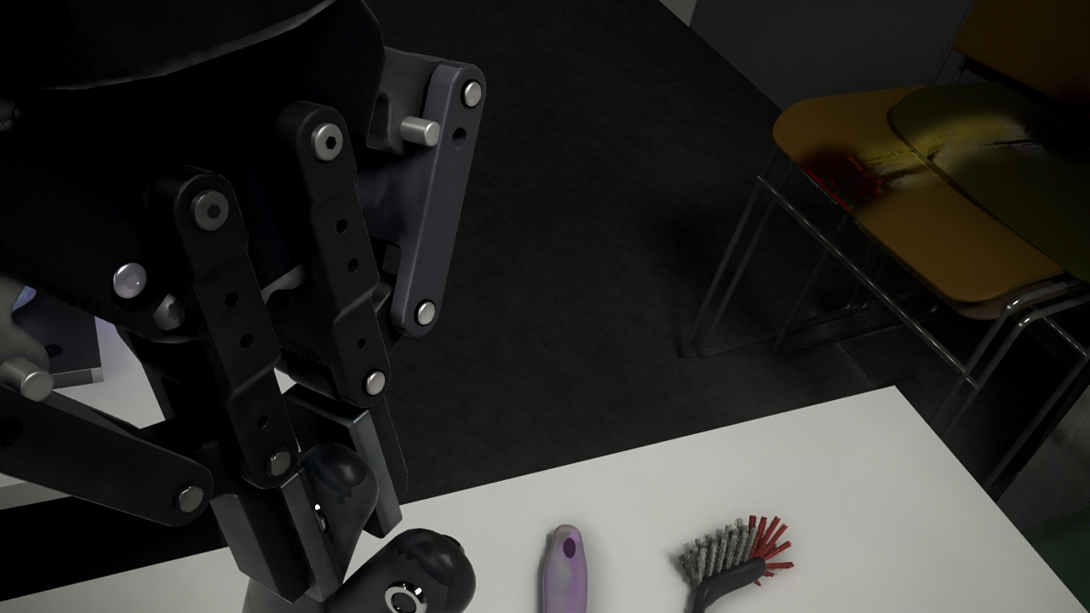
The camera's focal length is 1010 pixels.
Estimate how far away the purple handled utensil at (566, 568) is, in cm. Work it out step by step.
Real span ≈ 2.8 cm
Edges: (544, 568), (587, 568)
Span in the image = 587 - 544 = 43 px
Depth = focal length × real span / span in the image = 1010 × 2.8 / 43 = 65.8 cm
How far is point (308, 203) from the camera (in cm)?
17.8
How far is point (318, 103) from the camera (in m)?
0.183
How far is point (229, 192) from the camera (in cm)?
16.2
